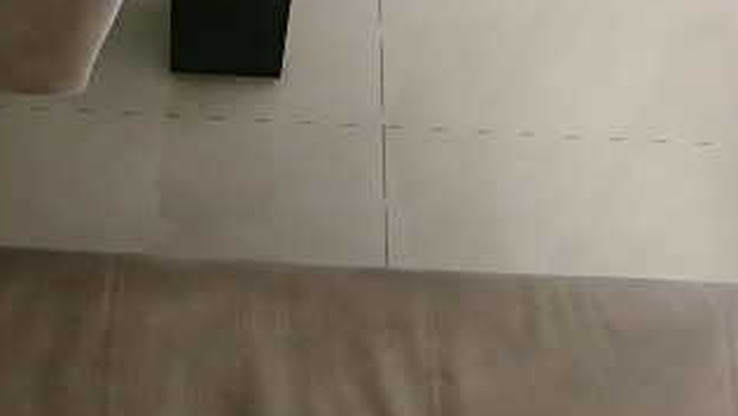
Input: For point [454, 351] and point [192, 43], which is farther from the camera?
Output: point [192, 43]
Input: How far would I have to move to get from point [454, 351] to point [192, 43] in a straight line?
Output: 0.66 m
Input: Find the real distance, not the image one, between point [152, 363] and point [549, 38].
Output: 0.89 m
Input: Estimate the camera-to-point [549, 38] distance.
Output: 1.87 m
